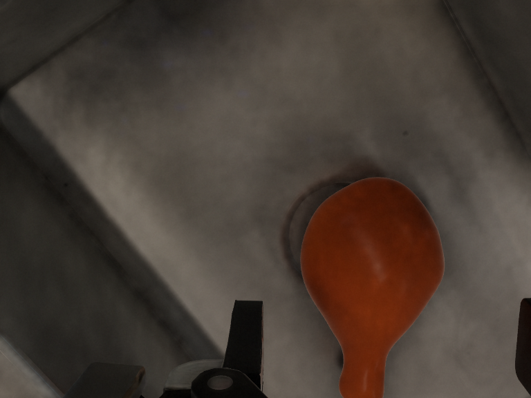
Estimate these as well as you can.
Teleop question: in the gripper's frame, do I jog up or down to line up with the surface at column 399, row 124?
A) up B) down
A) up
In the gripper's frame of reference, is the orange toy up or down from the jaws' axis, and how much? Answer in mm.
2 mm up.
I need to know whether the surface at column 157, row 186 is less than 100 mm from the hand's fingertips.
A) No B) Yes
B) Yes
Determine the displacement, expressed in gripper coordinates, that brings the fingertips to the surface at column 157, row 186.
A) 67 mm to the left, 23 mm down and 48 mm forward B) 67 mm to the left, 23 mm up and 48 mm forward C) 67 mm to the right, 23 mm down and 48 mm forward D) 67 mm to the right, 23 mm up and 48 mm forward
B) 67 mm to the left, 23 mm up and 48 mm forward
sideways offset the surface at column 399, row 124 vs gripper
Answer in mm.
13 mm to the right.
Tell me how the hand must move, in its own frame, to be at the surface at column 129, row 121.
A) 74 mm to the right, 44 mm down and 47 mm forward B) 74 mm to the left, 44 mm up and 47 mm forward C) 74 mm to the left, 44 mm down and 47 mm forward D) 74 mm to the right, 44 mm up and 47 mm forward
B) 74 mm to the left, 44 mm up and 47 mm forward
